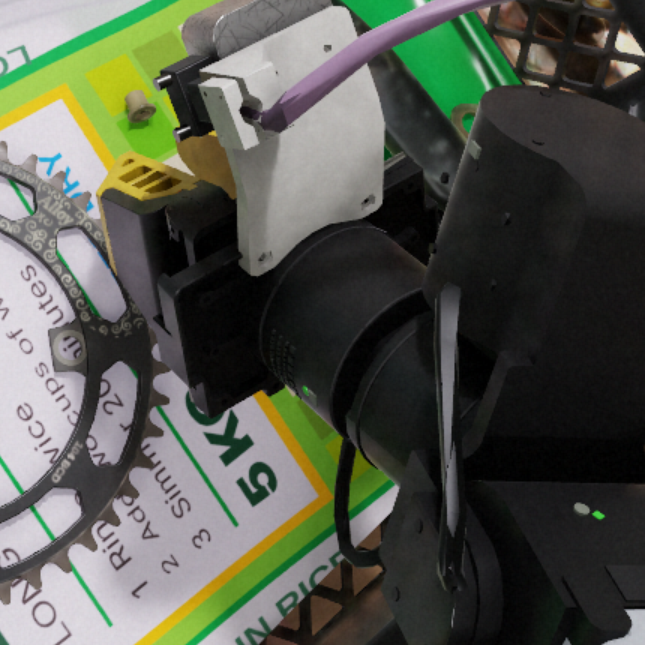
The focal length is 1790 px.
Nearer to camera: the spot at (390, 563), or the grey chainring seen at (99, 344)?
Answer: The spot at (390, 563)
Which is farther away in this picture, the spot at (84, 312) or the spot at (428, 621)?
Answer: The spot at (84, 312)
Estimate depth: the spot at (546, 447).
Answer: Around 0.484 metres
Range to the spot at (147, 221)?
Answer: Around 0.569 metres
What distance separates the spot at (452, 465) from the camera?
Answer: Around 0.451 metres
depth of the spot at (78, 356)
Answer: Around 0.664 metres
